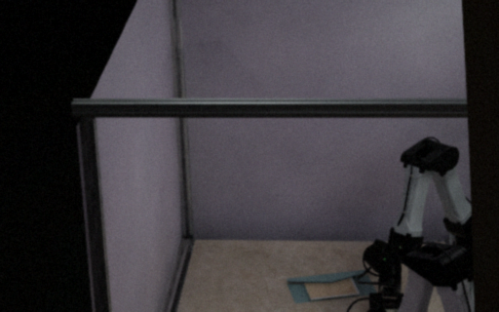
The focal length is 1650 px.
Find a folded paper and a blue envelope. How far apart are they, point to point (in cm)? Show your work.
Folded paper: at (338, 292), depth: about 432.5 cm
Blue envelope: at (296, 292), depth: about 434.0 cm
Gap in the image plane: about 10.9 cm
Depth gap = 434.0 - 432.5 = 1.5 cm
Total distance = sqrt(gap in the image plane^2 + depth gap^2) = sqrt(10.9^2 + 1.5^2) = 11.0 cm
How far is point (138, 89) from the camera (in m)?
3.976
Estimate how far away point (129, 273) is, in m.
3.852
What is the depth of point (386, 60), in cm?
447.9
